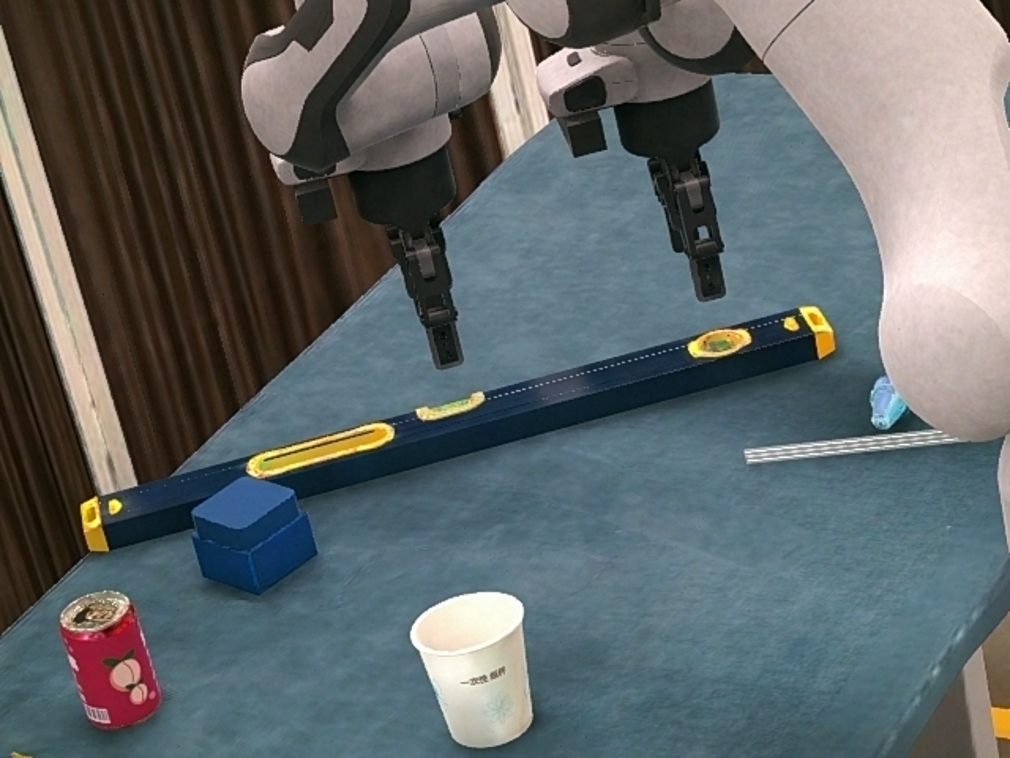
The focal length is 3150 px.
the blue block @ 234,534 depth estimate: 2.25 m
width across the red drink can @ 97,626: 0.05 m
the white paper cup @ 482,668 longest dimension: 0.10 m
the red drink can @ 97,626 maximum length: 0.09 m
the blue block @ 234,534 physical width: 0.09 m
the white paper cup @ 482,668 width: 0.06 m
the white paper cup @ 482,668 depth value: 2.00 m
